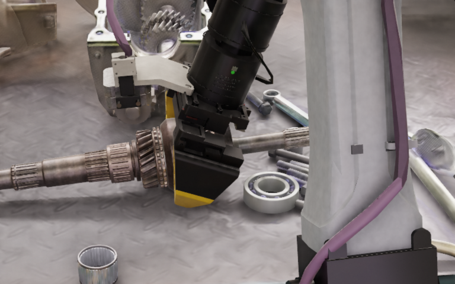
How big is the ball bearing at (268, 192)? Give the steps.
True span ≈ 5.1 cm
Endpoints: (243, 192), (299, 192)
Span in pixels = 299 − 243 = 56 px
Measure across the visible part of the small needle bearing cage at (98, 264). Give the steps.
True span ≈ 3.2 cm
Endpoints: (77, 264), (117, 264)
Span in pixels = 117 − 77 = 40 px
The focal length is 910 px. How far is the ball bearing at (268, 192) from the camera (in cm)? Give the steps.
Distance from the camera = focal length × true span / span in pixels = 910 × 5.1 / 56 = 82.9 cm
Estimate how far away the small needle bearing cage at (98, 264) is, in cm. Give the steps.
Distance from the camera = focal length × true span / span in pixels = 910 × 3.2 / 40 = 72.8 cm
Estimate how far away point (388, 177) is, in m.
0.512
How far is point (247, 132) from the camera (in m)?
0.969
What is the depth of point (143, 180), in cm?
83.3
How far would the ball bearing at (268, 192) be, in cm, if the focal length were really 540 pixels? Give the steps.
Distance from the camera = focal length × true span / span in pixels = 540 × 5.1 / 56 = 49.2 cm
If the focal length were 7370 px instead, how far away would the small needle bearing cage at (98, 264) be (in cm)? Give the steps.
Distance from the camera = focal length × true span / span in pixels = 7370 × 3.2 / 40 = 589.6 cm
